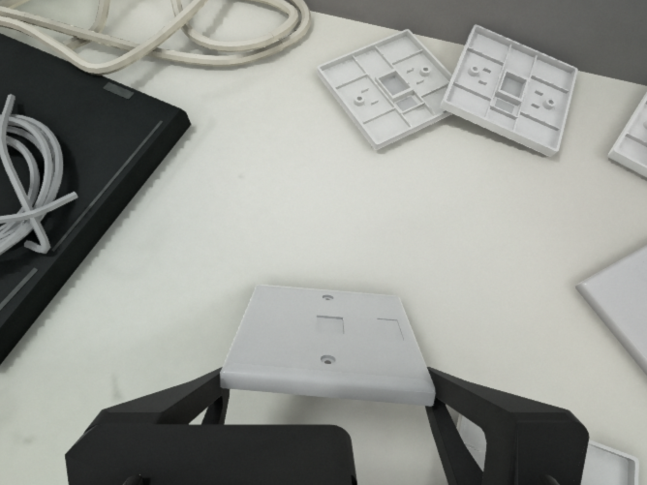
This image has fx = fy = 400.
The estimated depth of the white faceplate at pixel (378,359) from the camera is 7.1 in.
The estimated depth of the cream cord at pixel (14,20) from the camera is 12.3 in.
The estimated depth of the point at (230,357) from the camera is 6.7 in.
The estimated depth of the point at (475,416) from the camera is 5.3 in.
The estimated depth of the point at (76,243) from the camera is 9.7 in.
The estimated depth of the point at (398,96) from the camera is 12.2 in.
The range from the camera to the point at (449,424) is 6.6 in.
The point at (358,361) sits 6.9 in from the camera.
